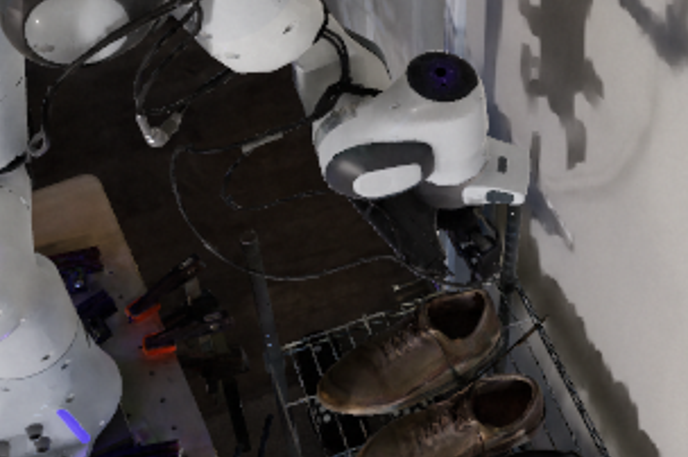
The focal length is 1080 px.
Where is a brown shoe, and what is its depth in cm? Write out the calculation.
Pixel: (446, 324)
Opposite edges: (341, 411), (495, 310)
Span in the image = √((495 − 341)² + (411 − 310)²) = 184 px
True span ≈ 25.9 cm
Distance from the camera = focal length × true span ÷ span in the image = 1080 × 25.9 ÷ 184 = 152.0 cm
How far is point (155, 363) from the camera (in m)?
1.300
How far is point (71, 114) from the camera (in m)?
2.643
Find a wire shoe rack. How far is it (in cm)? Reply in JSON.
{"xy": [274, 354], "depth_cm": 157.6}
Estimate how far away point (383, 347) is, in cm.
153.2
